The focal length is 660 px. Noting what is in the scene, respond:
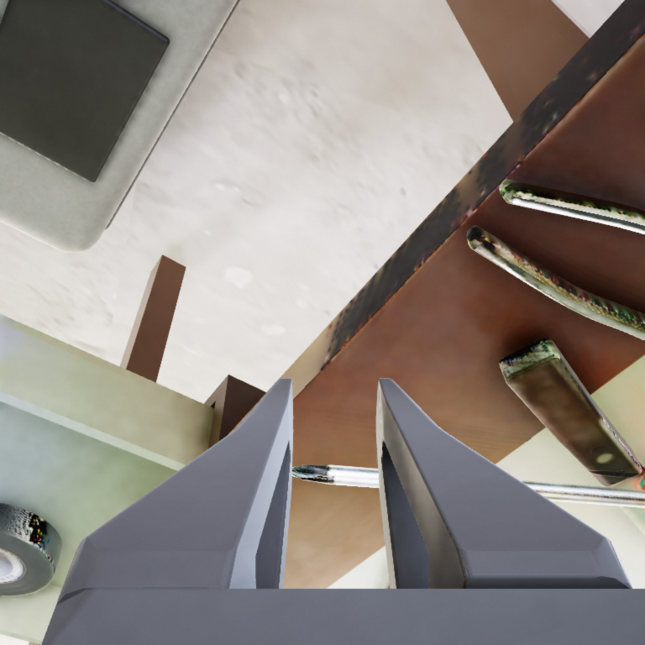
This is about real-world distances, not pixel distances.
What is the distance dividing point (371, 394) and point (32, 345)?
0.532 feet

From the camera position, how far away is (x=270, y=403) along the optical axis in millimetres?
130

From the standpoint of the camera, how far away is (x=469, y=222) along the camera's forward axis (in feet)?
0.656

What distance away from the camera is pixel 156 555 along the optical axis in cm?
7.6

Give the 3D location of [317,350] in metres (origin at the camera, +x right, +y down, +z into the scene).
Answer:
(-0.002, 0.011, 0.250)

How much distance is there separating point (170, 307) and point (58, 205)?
0.254m

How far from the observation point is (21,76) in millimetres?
702

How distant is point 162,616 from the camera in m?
0.071

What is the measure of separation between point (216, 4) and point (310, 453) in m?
0.560

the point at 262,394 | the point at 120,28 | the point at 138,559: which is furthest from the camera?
the point at 120,28

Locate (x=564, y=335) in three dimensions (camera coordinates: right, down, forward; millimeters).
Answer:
(84, 4, 229)

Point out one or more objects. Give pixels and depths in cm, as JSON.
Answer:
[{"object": "flat brownish bar", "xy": [592, 427], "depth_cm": 24.2}]

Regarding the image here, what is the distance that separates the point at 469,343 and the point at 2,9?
2.155 feet

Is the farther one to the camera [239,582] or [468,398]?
[468,398]

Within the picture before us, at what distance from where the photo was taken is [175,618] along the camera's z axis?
7.0cm

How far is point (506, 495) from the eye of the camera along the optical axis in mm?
90

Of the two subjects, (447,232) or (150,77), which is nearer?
(447,232)

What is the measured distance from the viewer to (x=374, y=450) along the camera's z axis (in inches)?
10.56
